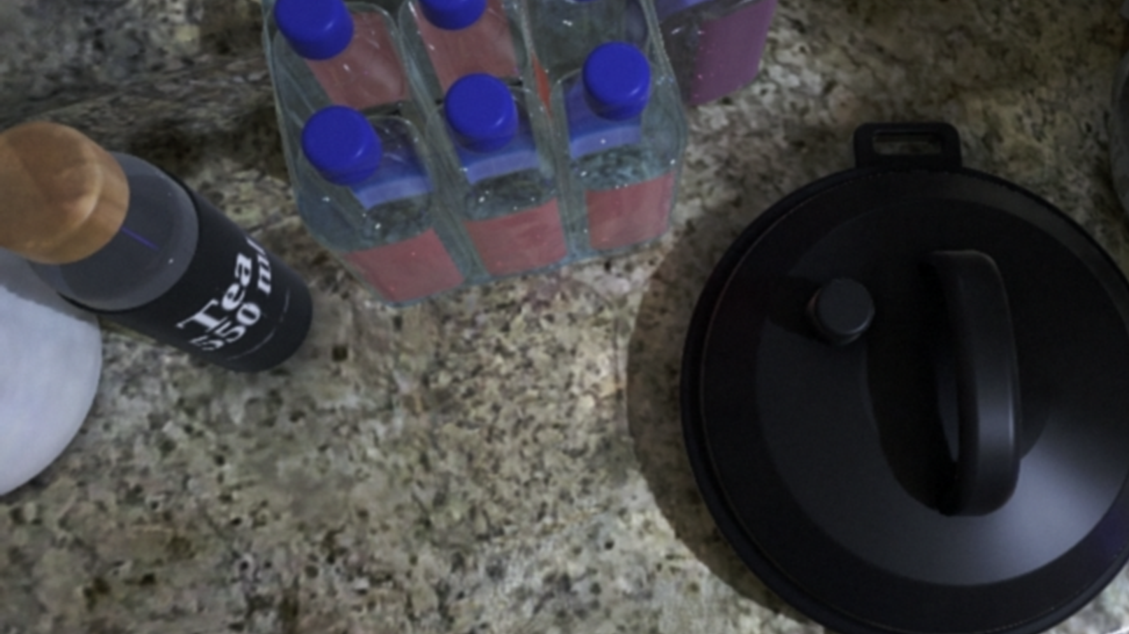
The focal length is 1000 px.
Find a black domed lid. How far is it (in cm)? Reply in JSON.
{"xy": [945, 439], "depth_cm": 50.2}
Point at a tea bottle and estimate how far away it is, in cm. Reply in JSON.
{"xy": [51, 176], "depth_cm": 36.5}
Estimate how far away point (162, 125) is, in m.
0.595
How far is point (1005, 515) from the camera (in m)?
0.499
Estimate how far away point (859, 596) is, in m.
0.508
